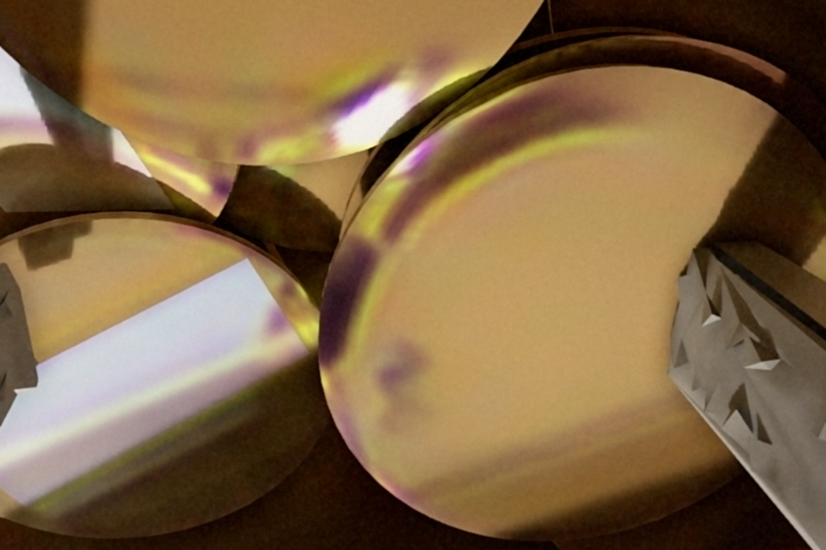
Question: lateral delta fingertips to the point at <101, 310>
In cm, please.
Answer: Roughly 3.1 centimeters left.

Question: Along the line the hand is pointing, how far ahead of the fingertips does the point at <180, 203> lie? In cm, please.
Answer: Close to 1.5 centimeters.

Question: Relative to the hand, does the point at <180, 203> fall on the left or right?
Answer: That's left.

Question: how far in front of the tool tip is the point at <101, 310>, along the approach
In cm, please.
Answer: Something like 1.2 centimeters.

